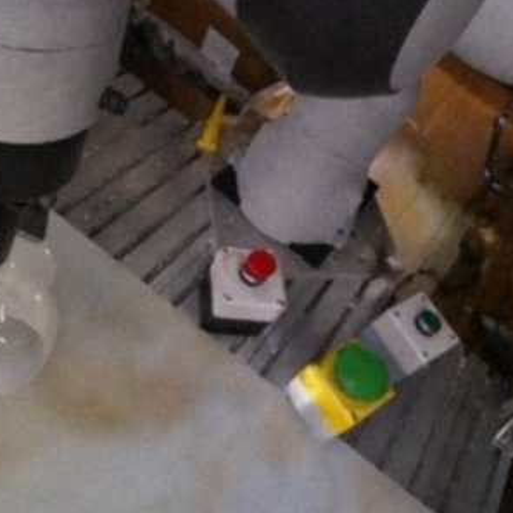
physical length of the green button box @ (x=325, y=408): 10 cm
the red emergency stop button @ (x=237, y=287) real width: 9 cm
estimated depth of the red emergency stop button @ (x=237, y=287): 56 cm
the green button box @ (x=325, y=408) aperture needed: 7 cm
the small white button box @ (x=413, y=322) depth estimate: 62 cm
